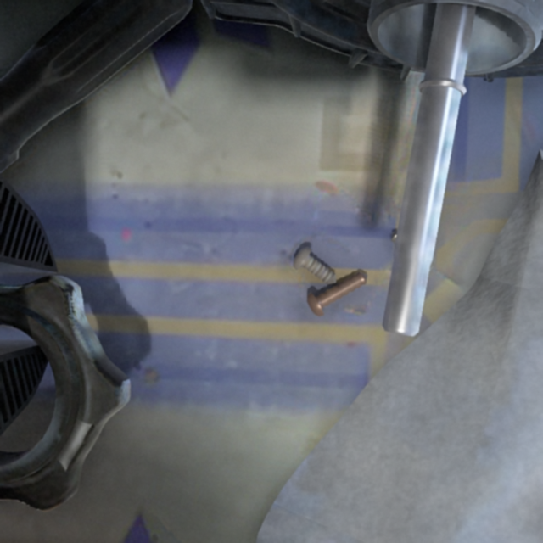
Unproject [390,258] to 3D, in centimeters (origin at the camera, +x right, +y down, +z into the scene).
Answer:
(3.8, -0.4, 19.6)

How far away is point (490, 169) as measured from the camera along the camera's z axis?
194mm

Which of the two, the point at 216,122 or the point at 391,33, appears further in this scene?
the point at 216,122

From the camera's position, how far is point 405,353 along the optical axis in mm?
192

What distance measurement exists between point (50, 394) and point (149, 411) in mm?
35

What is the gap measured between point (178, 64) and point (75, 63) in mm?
34

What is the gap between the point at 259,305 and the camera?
201mm

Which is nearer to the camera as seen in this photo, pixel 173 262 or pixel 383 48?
pixel 383 48

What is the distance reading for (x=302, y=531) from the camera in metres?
0.19

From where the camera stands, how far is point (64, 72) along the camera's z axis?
0.19m

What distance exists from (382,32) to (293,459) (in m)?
0.13

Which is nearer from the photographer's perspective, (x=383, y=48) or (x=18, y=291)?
(x=383, y=48)

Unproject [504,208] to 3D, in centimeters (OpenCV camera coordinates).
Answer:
(7.3, -2.0, 19.3)

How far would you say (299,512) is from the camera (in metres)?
0.19

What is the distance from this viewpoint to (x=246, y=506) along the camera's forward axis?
198 millimetres

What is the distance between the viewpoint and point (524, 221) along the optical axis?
0.18m

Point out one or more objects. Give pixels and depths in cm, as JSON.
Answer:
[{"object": "black plastic lock nut", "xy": [54, 467], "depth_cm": 16.8}]

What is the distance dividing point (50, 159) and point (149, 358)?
7.7 centimetres
